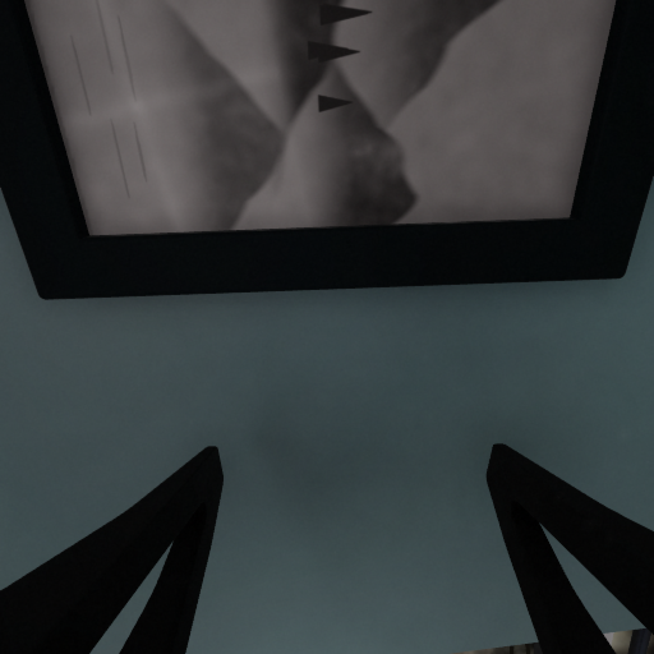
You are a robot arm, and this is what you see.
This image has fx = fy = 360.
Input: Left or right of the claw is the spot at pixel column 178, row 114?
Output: Left
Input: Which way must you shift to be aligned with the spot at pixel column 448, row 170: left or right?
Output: Right
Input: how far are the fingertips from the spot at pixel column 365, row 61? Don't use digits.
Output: One hundred one millimetres
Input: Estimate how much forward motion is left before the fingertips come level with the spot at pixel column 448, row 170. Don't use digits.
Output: Fifteen millimetres
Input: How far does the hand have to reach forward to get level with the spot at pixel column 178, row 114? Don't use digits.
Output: Fourteen millimetres
